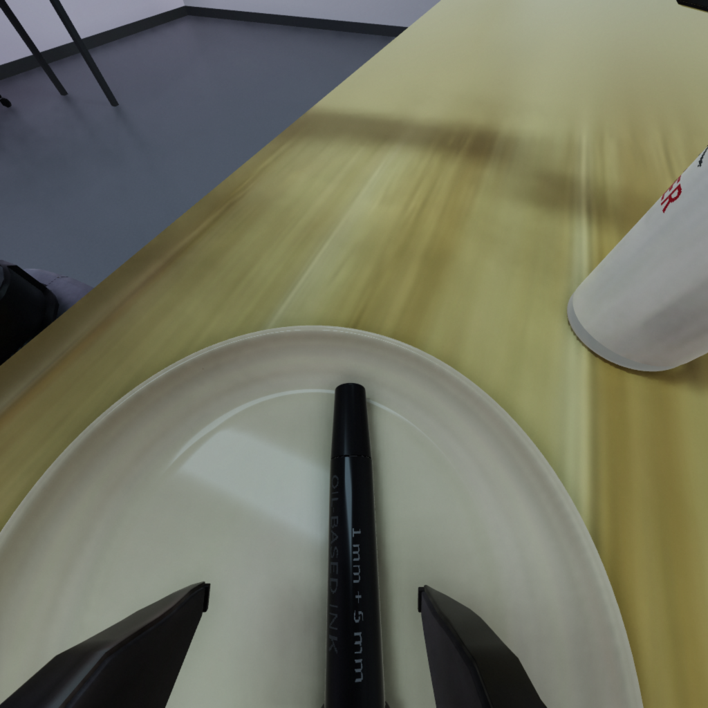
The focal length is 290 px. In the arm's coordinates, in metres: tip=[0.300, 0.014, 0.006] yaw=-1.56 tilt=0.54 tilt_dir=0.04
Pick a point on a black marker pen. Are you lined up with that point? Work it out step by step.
Black marker pen: at (355, 677)
Where the gripper would land: (328, 572)
Error right in the picture ≈ 0.009 m
Error up in the picture ≈ -0.021 m
Picture right, in the arm's axes = (cos(yaw), sin(yaw)) = (cos(-1.56), sin(-1.56)) = (0.011, -1.000)
Picture up, in the arm's axes = (-sin(yaw), cos(yaw)) = (1.000, 0.011)
Move = error right · picture right + error up · picture up = 0.009 · (0.011, -1.000) + (-0.021) · (1.000, 0.011) = (-0.021, -0.009) m
Goal = tip + move = (0.300, 0.014) + (-0.021, -0.009) = (0.279, 0.005) m
Distance to move = √((-0.021)² + (-0.009)²) = 0.023 m
Lined up (within 0.02 m)? 0.023 ≥ 0.02, so no
